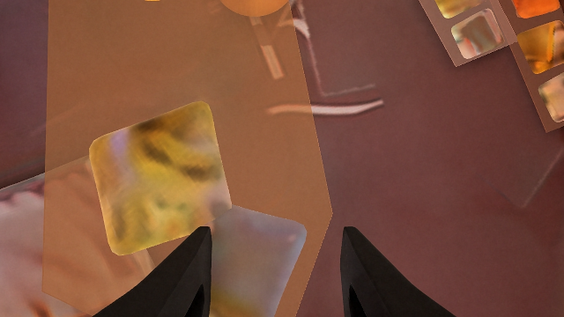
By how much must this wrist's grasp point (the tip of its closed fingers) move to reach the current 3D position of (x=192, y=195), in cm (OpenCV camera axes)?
(-2.3, -1.3, 0.1)

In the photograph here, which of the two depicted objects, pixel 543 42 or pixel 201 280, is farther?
pixel 543 42

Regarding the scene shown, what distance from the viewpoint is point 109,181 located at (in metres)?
0.113

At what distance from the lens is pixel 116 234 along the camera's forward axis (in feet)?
0.365

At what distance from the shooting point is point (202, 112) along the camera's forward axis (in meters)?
0.117

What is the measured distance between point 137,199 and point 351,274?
0.195 feet

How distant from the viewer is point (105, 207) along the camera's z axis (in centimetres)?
11.3

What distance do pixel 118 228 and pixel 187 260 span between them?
0.113ft

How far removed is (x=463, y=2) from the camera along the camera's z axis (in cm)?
30.9

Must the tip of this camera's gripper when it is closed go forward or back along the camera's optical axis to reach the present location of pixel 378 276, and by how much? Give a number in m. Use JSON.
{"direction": "back", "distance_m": 0.032}

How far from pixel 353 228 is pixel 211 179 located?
40 millimetres

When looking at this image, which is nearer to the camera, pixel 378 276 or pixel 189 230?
pixel 378 276

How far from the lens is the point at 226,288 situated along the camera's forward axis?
0.360 feet

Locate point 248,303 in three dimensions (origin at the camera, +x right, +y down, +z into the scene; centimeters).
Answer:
(-0.9, 3.8, 10.9)

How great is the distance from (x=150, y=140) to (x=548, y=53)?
0.313 meters

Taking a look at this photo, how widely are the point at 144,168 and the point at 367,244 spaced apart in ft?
0.205

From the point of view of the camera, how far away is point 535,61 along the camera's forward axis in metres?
0.308

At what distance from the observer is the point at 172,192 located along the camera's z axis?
11.3cm

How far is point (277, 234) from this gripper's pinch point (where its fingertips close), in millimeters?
3

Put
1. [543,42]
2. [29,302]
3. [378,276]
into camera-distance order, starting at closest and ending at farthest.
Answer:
[378,276] < [29,302] < [543,42]

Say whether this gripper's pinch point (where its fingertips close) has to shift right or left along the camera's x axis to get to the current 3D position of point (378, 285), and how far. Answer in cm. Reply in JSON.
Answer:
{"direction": "right", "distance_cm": 1.9}

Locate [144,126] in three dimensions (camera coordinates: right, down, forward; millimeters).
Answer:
(-38, -9, 116)

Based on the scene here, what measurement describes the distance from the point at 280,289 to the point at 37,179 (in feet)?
0.760

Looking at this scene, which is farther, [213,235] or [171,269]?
[213,235]

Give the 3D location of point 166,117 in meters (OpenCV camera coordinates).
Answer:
(-0.033, -0.012, 0.117)

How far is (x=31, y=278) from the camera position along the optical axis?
0.864ft

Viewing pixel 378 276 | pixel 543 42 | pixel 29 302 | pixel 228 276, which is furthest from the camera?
pixel 543 42
